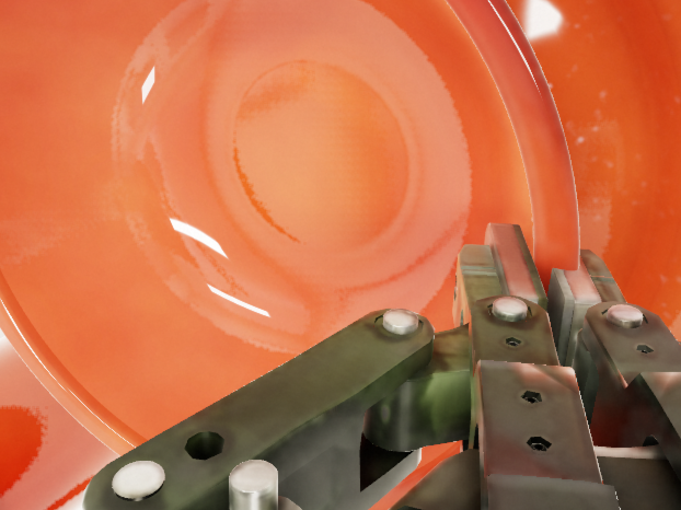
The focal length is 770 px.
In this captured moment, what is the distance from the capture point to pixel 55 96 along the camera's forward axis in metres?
0.213

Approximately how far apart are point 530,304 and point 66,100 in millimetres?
150

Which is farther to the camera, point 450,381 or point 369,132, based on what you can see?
point 369,132

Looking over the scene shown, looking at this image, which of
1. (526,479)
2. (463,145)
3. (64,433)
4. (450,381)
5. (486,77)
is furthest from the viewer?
(64,433)

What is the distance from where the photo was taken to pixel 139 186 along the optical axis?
23.8 centimetres

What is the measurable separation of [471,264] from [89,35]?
0.125 meters

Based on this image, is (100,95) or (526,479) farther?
(100,95)

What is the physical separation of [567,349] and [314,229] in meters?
0.109

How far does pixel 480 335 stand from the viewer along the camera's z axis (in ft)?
0.378

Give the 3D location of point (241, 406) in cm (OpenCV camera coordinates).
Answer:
(-1.3, 1.9, 9.8)

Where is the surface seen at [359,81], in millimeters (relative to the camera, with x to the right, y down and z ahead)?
(5, -46, 204)

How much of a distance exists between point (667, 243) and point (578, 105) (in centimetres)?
4.1

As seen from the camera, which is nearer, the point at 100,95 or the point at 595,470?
the point at 595,470

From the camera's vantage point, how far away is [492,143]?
0.611 ft

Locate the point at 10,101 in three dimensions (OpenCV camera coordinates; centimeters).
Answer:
(-8.7, -4.0, 20.5)

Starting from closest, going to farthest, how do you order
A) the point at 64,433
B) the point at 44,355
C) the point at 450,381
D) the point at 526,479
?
the point at 526,479
the point at 450,381
the point at 44,355
the point at 64,433

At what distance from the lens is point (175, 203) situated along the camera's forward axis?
0.241 meters

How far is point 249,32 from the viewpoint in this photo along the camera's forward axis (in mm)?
212

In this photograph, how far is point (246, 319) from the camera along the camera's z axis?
9.48 inches

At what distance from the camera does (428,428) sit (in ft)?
0.387

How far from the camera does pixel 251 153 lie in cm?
22.7

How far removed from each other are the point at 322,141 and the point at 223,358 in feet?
0.238

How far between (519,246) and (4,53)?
13.7 cm
